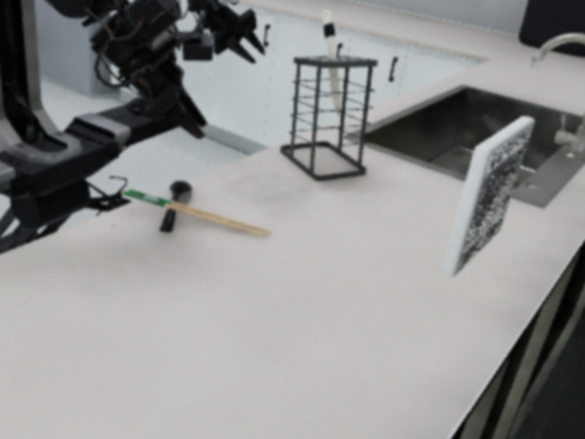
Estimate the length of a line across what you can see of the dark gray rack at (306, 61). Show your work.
True size ≈ 14.8 cm
Edge pixels: (292, 113), (369, 122)
Apparent size = √((369 − 292)² + (122 − 113)²) = 78 px
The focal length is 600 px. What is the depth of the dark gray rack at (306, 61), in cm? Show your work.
Distance from the camera = focal length × true size ÷ apparent size = 600 × 14.8 ÷ 78 = 113.8 cm
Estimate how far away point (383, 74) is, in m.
2.546
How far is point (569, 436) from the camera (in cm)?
168.2
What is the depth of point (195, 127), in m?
0.883
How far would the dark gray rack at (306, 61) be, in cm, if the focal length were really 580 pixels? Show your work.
Distance from the camera = focal length × true size ÷ apparent size = 580 × 14.8 ÷ 78 = 110.1 cm
